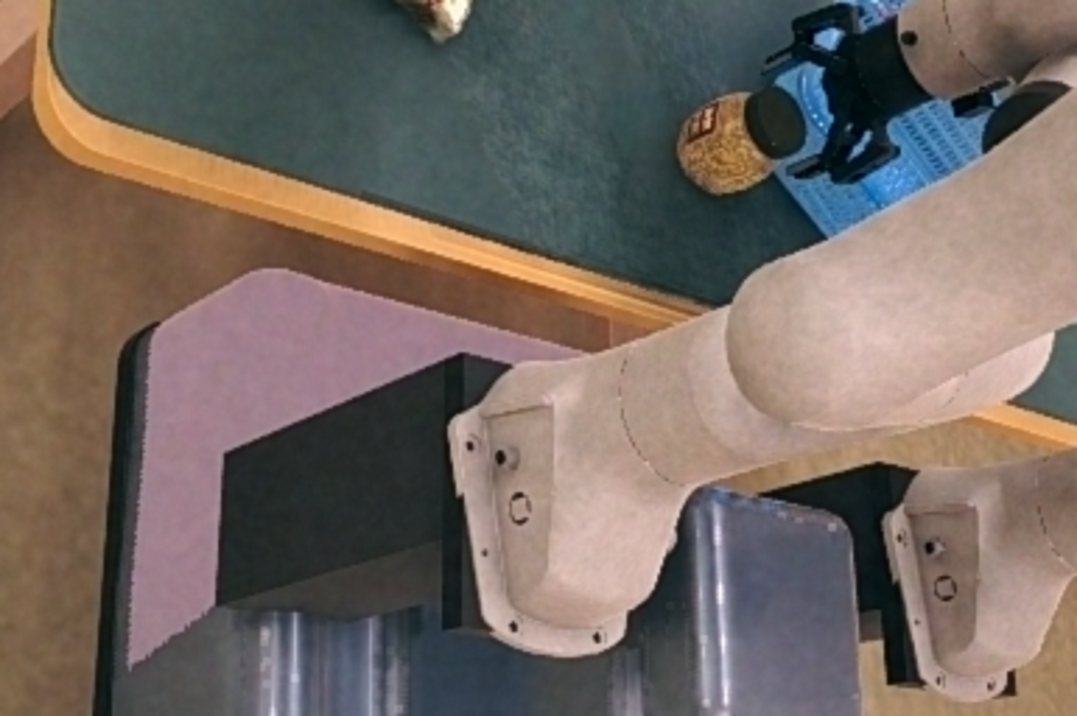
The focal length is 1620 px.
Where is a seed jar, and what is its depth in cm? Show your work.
Pixel: (723, 146)
Edge pixels: (705, 103), (741, 189)
Apparent size = √((741 − 705)² + (189 − 103)²) = 93 px
Real size ≈ 8.3 cm
Depth = focal length × real size / apparent size = 1620 × 8.3 / 93 = 144.6 cm
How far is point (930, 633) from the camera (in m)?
1.48
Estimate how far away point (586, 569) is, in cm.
113.1
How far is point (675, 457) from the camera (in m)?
1.08
